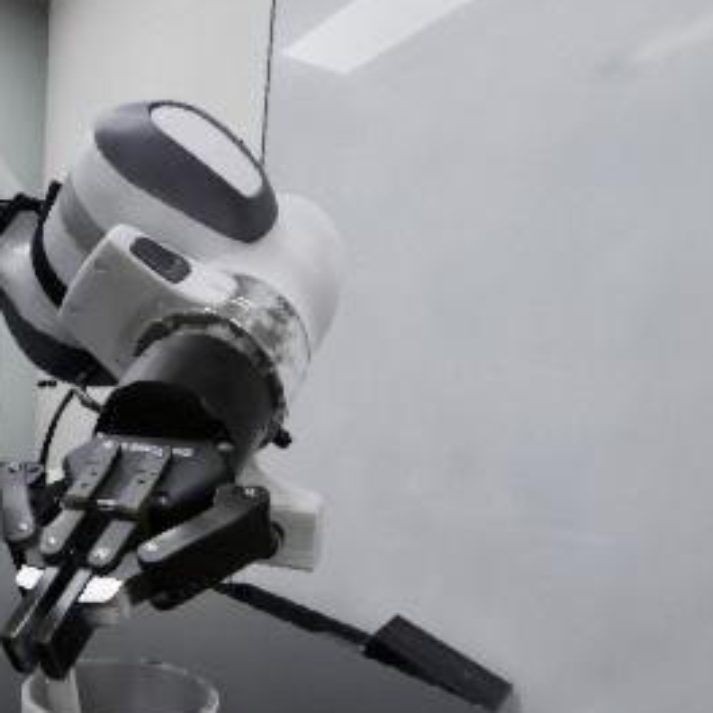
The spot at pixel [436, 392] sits 1.4 m from the camera.
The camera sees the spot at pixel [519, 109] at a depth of 1.3 m.
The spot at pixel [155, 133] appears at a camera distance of 0.4 m.
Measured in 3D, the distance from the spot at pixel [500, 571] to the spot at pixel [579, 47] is 0.7 m.
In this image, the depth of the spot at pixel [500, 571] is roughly 1.2 m.
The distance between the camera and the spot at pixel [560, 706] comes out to 1.1 m.
